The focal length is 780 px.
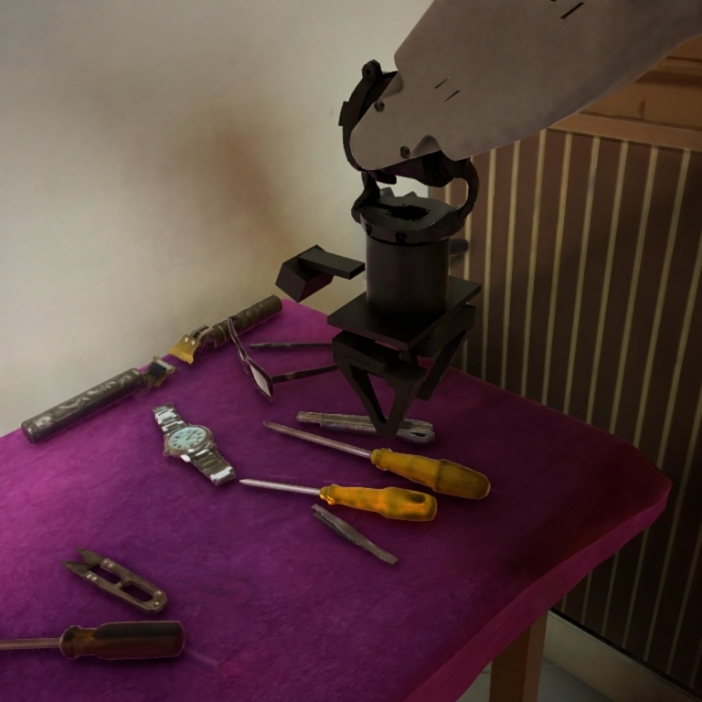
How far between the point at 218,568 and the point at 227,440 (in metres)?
0.151

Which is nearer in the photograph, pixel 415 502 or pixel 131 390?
pixel 415 502

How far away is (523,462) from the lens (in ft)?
2.122

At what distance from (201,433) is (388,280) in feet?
0.829

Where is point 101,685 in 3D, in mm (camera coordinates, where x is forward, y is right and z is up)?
(484, -155, -207)

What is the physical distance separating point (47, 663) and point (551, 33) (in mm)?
473

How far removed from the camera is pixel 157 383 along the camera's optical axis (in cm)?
76.5

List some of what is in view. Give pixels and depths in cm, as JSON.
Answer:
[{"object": "grey trimmer", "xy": [76, 408], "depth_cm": 71.0}, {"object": "red black nut driver", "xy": [104, 640], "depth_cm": 48.7}, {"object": "long yellow screwdriver", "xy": [420, 472], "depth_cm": 61.4}, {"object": "thread snips", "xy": [90, 576], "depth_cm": 55.3}, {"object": "white faced silver watch", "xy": [175, 444], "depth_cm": 66.6}, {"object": "utility knife", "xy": [332, 424], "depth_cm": 69.2}]

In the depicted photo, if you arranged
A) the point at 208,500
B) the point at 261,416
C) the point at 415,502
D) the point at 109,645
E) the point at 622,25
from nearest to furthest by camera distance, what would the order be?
the point at 622,25 → the point at 109,645 → the point at 415,502 → the point at 208,500 → the point at 261,416

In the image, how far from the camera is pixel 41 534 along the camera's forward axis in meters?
0.601

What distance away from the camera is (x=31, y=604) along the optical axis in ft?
1.779

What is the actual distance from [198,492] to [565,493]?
29.3 cm

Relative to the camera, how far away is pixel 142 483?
64.6cm

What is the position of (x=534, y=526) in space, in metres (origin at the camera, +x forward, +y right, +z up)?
(0.583, 0.137, -0.131)

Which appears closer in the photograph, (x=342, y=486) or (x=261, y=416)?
(x=342, y=486)

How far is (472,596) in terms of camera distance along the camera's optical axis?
53.0cm

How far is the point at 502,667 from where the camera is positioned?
31.76 inches

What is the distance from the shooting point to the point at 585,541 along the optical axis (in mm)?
600
